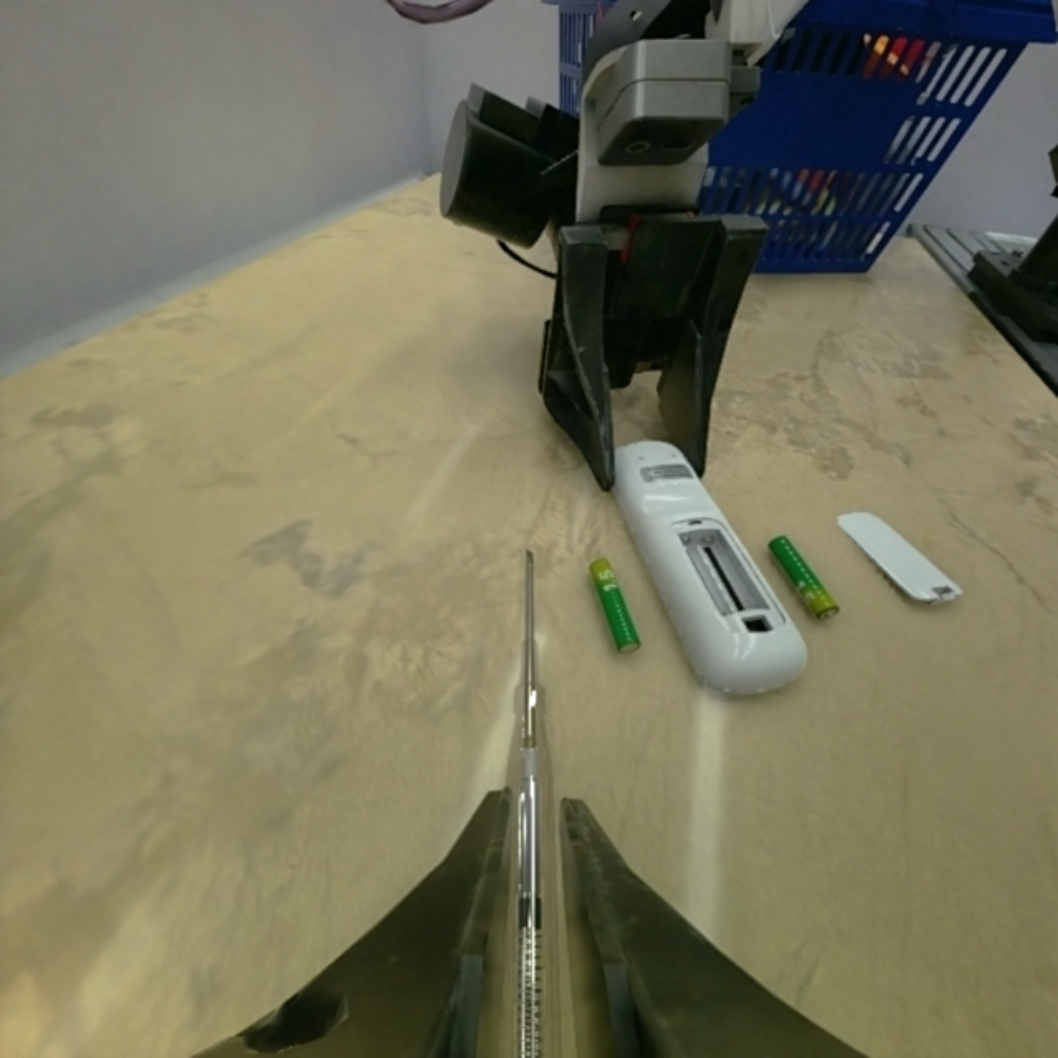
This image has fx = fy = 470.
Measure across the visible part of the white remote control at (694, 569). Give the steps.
Actual size ≈ 4.4 cm
Edges: (658, 588), (743, 545)
Size in pixels = √((743 - 658)² + (588 - 545)²) = 95 px
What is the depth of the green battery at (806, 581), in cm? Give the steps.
Actual size ≈ 4.4 cm
Edges: (775, 537), (831, 617)
Size in pixels = √((831 - 775)² + (617 - 537)²) = 98 px
Depth = focal length · actual size / size in pixels = 470 · 4.4 / 98 = 21.1 cm
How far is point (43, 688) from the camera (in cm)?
17.3
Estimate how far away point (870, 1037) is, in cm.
12.4
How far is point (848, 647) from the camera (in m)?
0.203
